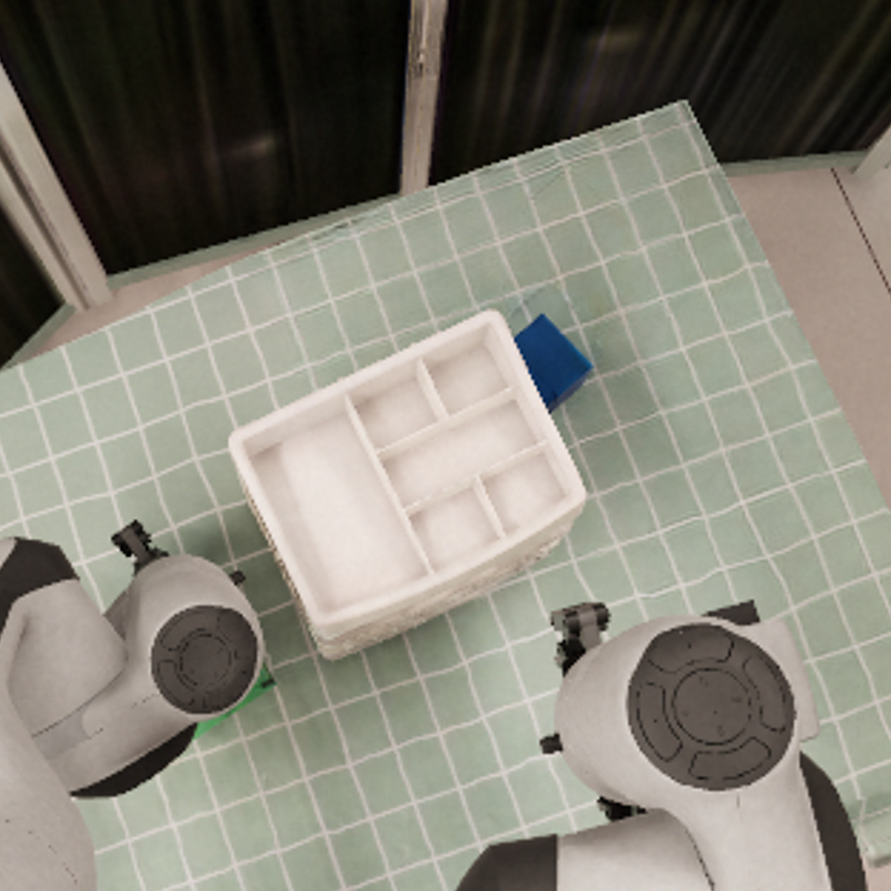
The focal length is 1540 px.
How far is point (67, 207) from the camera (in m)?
1.792
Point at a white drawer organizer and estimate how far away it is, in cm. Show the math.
Pixel: (384, 532)
Opposite edges: (273, 553), (550, 417)
Size in the image = sqrt((550 - 273)^2 + (553 - 417)^2) = 309 px
Actual size: about 22.0 cm
Depth = focal length * actual size / size in the image = 1540 * 22.0 / 309 = 109.6 cm
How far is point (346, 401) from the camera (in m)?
1.107
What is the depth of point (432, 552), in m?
1.119
